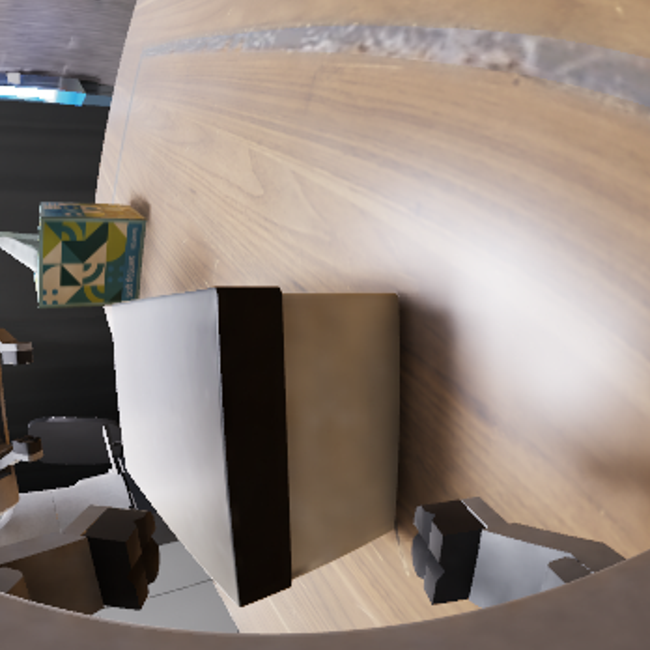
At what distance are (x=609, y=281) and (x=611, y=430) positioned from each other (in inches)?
1.77

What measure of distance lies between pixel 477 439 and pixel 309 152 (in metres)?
0.163

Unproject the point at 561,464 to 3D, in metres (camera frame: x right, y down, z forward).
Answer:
(0.079, 0.045, 0.116)

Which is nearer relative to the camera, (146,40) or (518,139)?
(518,139)

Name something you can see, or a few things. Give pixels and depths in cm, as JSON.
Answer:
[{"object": "patterned tissue box", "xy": [92, 247], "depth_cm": 41.2}]

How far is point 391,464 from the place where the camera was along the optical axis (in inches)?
6.59

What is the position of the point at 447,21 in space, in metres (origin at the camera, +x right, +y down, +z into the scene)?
(0.054, -0.124, 0.132)

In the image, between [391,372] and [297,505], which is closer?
[297,505]

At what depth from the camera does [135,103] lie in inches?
19.90

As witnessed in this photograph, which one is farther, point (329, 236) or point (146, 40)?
point (146, 40)

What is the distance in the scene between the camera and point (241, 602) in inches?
4.64

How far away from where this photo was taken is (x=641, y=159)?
0.090 meters

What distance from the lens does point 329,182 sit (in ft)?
0.644

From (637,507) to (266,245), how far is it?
0.227 m

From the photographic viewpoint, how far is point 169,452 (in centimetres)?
15.8

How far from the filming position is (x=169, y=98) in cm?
38.3

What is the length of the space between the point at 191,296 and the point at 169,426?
2.42 inches

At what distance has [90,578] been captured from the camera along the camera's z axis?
0.060m
